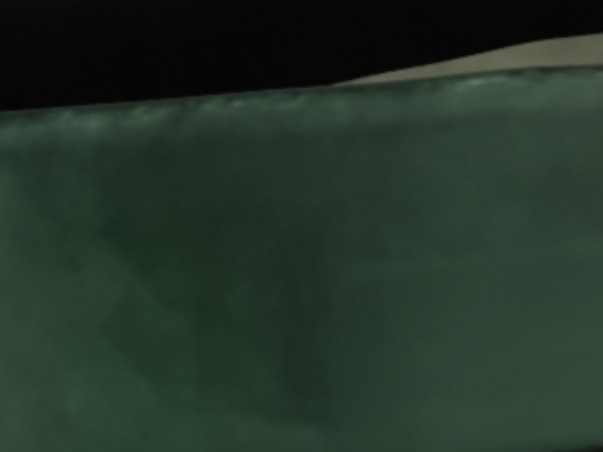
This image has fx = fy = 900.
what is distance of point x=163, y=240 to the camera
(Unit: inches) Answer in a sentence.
The distance between the lens and point x=163, y=240 is 9.7 inches.
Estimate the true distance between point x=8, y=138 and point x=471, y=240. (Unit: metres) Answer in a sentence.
The straight-line distance between point x=8, y=138 and point x=471, y=240 is 0.133 metres.
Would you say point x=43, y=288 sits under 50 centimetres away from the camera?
Yes
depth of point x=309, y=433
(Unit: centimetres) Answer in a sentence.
The depth of point x=309, y=433 is 23.0 centimetres.
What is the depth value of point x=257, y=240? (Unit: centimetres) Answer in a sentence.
The depth of point x=257, y=240 is 24.7 centimetres.
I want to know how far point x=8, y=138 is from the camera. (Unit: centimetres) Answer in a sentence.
Point x=8, y=138 appears at a camera distance of 25.3 centimetres.
